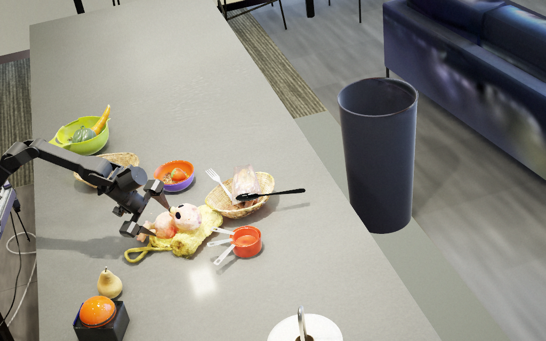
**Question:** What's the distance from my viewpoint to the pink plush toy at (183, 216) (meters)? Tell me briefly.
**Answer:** 1.93 meters from the camera.

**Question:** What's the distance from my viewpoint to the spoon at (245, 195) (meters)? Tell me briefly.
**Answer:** 2.07 meters from the camera.

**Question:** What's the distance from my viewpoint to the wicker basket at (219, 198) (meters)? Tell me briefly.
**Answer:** 2.15 meters from the camera.

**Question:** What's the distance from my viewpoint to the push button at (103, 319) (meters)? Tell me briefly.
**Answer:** 1.70 meters from the camera.

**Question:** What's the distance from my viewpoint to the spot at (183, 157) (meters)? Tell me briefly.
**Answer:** 2.42 meters from the camera.

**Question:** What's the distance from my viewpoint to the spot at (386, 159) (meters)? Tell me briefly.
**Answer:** 3.05 meters from the camera.

